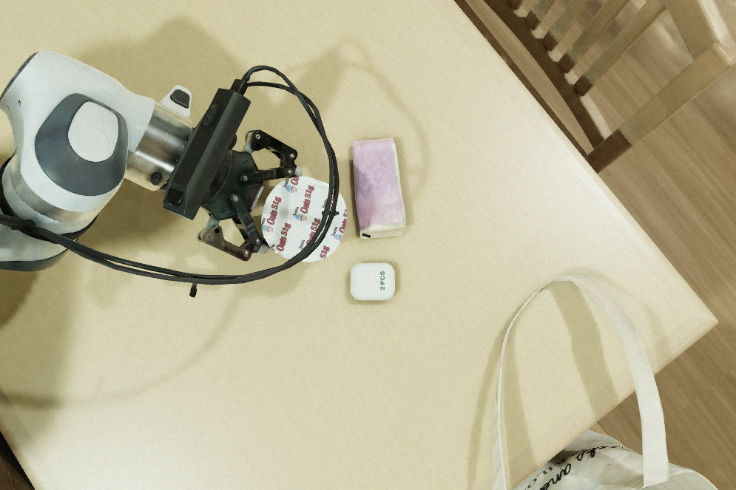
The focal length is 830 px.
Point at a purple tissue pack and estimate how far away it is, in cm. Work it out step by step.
Position in the image: (381, 163)
Edges: (371, 139), (384, 237)
Size in the image = √((384 - 371)² + (237 - 139)²) = 99 px
Real size ≈ 12.1 cm
Distance from the camera = focal length × real size / size in the image = 830 × 12.1 / 99 = 101.4 cm
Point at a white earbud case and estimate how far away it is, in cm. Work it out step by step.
Position in the image: (370, 276)
Edges: (349, 281), (394, 281)
Size in the image = 394 - 349 = 45 px
Real size ≈ 5.4 cm
Distance from the camera = focal length × real size / size in the image = 830 × 5.4 / 45 = 99.6 cm
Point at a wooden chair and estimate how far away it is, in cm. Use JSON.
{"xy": [723, 52], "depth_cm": 97.3}
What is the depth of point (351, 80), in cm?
106.7
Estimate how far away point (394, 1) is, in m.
1.09
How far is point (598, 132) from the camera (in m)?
1.31
